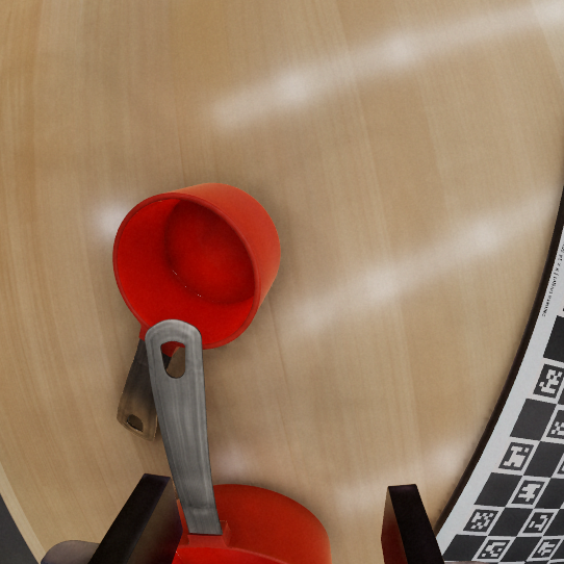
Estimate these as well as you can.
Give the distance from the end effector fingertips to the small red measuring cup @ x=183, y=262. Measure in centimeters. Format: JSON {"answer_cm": 10.0}
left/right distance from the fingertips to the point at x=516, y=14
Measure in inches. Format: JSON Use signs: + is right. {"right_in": 4.4}
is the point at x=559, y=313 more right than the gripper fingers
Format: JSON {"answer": true}
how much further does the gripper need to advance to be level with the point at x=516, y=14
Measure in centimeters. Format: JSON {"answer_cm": 8.9}
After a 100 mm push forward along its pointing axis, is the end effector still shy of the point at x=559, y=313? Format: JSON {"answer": false}
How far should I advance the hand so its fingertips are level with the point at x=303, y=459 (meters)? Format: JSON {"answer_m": 0.069}
